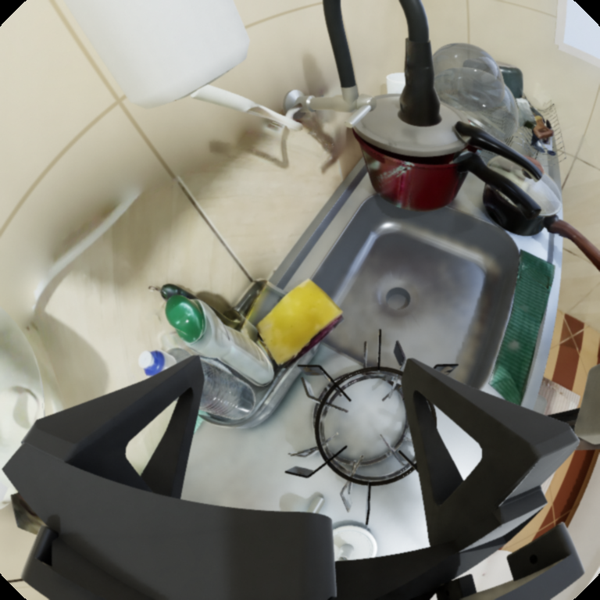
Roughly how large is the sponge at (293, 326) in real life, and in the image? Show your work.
Physical size ≈ 12.0 cm
Endpoints: (268, 349), (327, 296)
Size in the image = √((327 − 268)² + (349 − 296)²) = 79 px
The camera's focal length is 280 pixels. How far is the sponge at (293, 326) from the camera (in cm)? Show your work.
Distance = focal length × physical size / size in the image = 280 × 12.0 / 79 = 42.5 cm
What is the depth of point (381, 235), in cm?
66.9
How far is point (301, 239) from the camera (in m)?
0.571
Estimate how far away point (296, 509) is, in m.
0.355
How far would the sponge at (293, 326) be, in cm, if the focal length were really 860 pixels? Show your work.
Distance = focal length × physical size / size in the image = 860 × 12.0 / 79 = 130.6 cm
